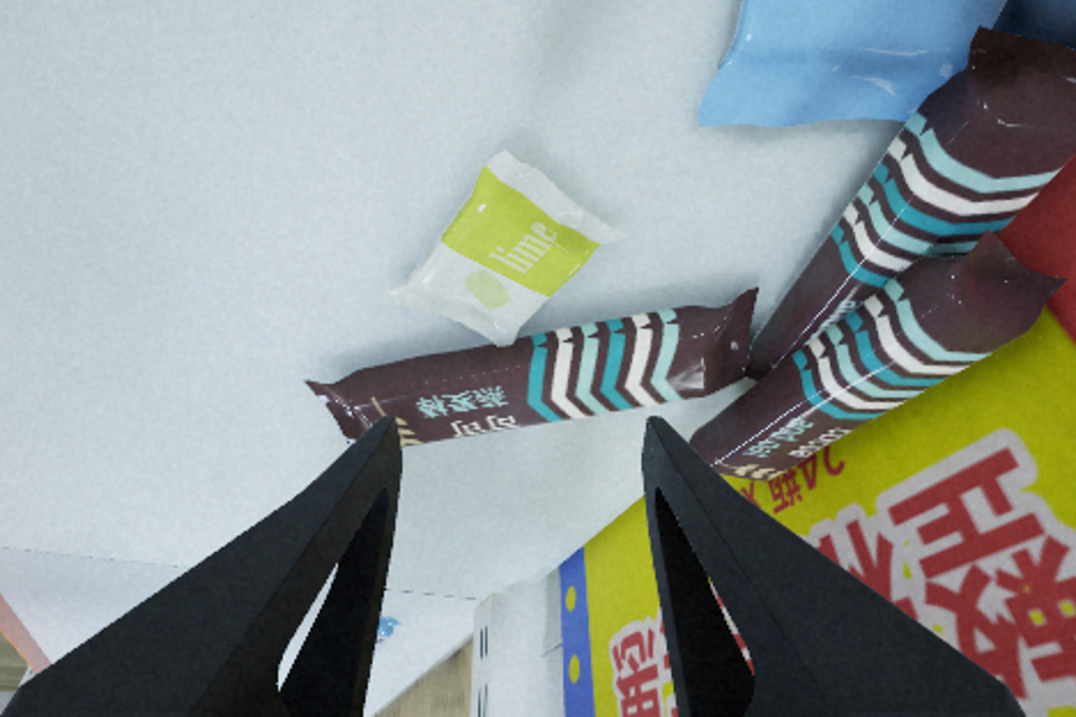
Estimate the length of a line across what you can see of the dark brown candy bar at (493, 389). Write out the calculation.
Actual span ≈ 14.1 cm
Opposite edges: (335, 421), (748, 338)
Span in pixels = √((748 − 335)² + (421 − 338)²) = 421 px
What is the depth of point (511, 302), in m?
0.169
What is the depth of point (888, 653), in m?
0.063
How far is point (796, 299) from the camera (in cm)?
16.7
